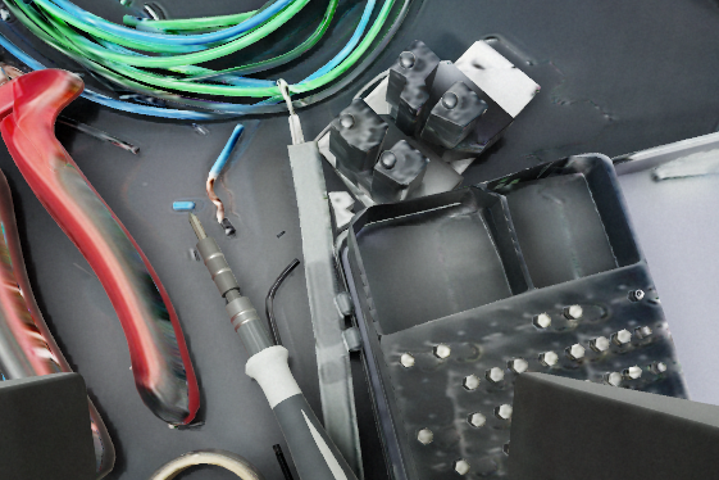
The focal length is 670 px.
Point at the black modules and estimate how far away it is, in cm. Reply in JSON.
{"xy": [390, 136], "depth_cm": 23.9}
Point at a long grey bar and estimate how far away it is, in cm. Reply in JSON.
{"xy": [335, 419], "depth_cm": 22.6}
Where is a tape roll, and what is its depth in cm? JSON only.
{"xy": [159, 479], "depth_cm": 21.5}
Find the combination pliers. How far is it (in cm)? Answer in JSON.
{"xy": [104, 243], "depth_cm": 22.2}
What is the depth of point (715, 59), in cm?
27.4
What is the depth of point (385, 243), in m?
0.229
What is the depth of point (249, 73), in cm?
25.9
